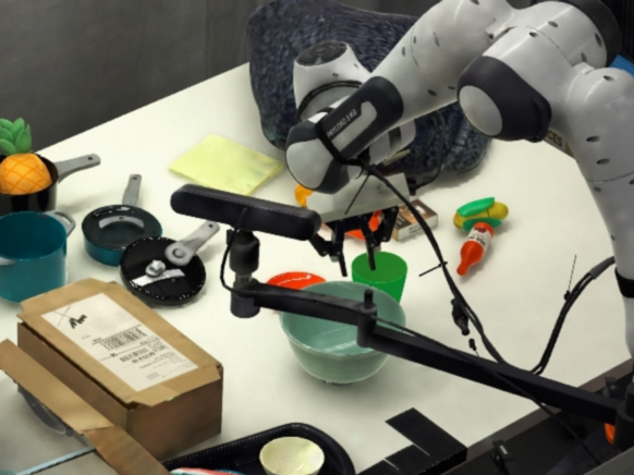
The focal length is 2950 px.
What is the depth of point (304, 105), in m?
3.801
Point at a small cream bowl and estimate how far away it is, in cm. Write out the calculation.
Position in the image: (292, 463)
Opposite edges: (261, 462), (323, 462)
Size in pixels = 323 - 261 = 62 px
Physical size ~ 7.9 cm
Depth = focal length * physical size / size in pixels = 2950 * 7.9 / 62 = 375.9 cm
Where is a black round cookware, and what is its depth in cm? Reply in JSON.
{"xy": [145, 269], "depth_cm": 408.6}
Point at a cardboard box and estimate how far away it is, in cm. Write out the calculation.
Position in the image: (88, 348)
Opposite edges: (34, 296), (195, 445)
Size in pixels = sqrt((195 - 34)**2 + (445 - 296)**2) = 219 px
Physical size ~ 29.3 cm
Depth = focal length * physical size / size in pixels = 2950 * 29.3 / 219 = 394.7 cm
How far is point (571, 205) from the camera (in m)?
4.304
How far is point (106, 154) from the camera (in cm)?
439.1
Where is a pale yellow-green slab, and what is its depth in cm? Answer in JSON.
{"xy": [208, 170], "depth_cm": 434.4}
